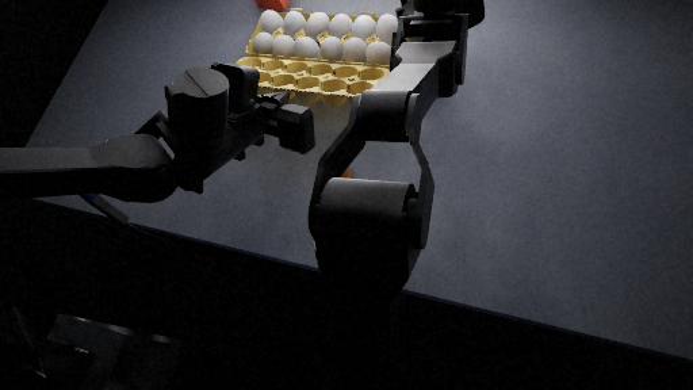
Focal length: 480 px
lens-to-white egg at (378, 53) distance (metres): 0.725
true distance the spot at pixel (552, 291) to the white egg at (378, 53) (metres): 0.413
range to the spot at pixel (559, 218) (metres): 0.607
